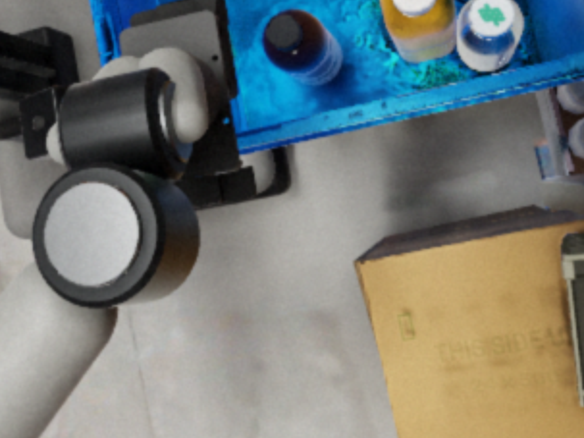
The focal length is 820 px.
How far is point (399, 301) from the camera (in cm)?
76.1
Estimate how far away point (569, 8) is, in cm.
68.1
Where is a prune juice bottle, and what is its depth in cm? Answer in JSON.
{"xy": [317, 47], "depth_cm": 82.2}
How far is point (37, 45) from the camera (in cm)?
122.4
